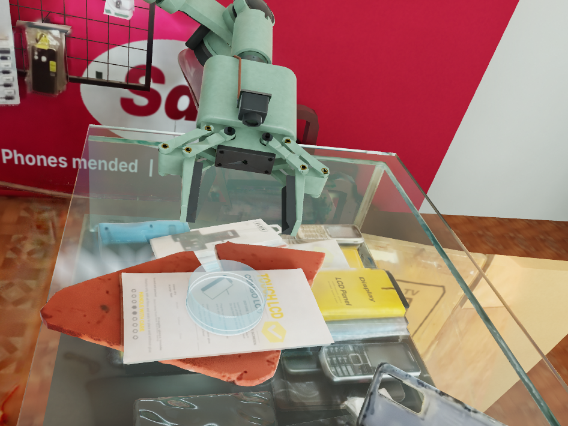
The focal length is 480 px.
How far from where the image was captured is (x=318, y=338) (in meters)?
0.415

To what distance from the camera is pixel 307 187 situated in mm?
436

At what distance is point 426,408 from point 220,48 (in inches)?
18.61

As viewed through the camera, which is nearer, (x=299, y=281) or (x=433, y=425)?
(x=433, y=425)

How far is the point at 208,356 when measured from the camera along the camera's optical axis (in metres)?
0.382

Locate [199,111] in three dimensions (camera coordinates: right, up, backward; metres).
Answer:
(-0.079, 0.096, -0.446)

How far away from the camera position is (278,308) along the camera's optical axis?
1.406 feet

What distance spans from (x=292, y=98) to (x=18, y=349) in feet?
4.610

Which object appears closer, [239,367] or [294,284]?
[239,367]

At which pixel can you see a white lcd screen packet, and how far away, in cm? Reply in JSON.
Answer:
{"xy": [151, 306], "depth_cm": 39.9}

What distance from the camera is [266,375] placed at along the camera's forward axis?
387 mm

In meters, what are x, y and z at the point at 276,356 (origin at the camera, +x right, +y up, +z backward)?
(-0.006, -0.121, -0.404)

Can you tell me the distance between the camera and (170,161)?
0.408 m

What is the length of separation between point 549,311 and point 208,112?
3.187 ft

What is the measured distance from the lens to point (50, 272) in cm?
174.3

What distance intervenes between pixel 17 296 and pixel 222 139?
152.3 centimetres

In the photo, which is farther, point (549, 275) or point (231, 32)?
point (549, 275)

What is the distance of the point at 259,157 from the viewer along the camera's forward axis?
0.428m
